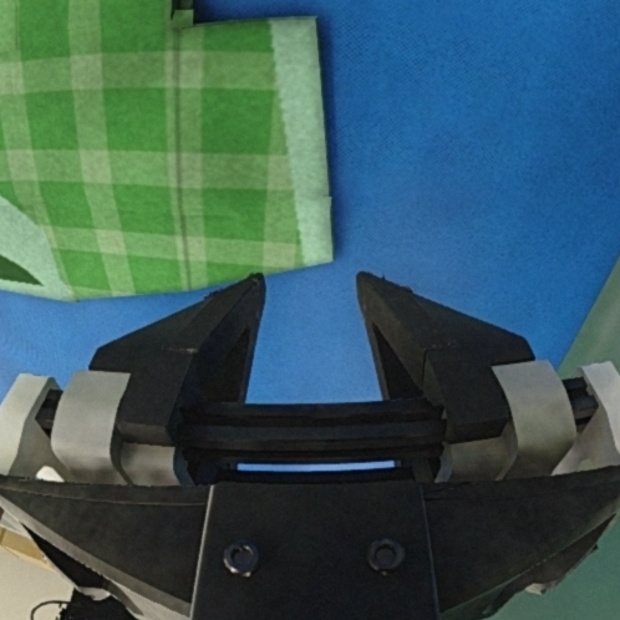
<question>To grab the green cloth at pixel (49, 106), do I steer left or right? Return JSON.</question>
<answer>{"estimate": "left"}</answer>
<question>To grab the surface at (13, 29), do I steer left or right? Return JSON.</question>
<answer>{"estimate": "left"}</answer>
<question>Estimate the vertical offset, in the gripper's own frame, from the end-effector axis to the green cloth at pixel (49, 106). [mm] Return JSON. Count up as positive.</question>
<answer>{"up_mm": 70}</answer>
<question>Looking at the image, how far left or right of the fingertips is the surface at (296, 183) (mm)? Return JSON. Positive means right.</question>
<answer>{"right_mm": -6}</answer>
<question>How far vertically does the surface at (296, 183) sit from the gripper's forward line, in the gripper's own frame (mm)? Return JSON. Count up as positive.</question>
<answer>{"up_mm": 30}</answer>
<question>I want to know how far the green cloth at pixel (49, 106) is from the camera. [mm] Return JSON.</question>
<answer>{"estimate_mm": 140}</answer>
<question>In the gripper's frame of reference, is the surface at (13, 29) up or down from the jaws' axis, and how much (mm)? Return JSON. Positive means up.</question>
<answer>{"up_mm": 106}</answer>
